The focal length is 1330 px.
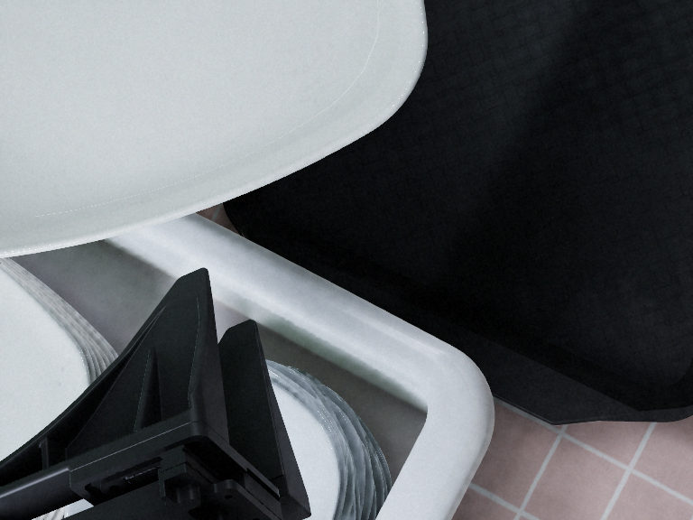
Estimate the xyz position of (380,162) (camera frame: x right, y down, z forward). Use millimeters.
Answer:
(19, -56, 759)

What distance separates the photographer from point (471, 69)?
75.4cm

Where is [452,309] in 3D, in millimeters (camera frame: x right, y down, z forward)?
(57, 27, 717)

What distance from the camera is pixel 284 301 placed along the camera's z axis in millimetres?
607

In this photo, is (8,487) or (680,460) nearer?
(8,487)

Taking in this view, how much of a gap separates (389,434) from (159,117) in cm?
24.8

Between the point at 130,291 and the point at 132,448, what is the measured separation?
1.199ft

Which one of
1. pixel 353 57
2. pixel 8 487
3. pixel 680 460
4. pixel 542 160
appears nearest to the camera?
pixel 8 487

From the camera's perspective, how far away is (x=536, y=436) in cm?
70.9

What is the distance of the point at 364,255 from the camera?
0.751 meters

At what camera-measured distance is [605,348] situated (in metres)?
0.703

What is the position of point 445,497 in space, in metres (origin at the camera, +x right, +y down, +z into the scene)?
(0.042, 0.102, 0.570)

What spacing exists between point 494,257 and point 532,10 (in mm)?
143

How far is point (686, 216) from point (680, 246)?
1.6cm

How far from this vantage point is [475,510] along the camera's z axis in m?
0.711

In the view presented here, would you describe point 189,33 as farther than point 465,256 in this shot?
No

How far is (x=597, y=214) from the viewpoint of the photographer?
2.355 ft

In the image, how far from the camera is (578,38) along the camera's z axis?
0.739 metres

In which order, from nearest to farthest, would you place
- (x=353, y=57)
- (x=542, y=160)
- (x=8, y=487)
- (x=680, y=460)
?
(x=8, y=487)
(x=353, y=57)
(x=680, y=460)
(x=542, y=160)

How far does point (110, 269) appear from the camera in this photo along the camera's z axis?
2.604 ft

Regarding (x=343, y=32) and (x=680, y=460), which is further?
(x=680, y=460)

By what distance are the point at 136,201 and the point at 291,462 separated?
135 mm

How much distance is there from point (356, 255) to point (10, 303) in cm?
19.6
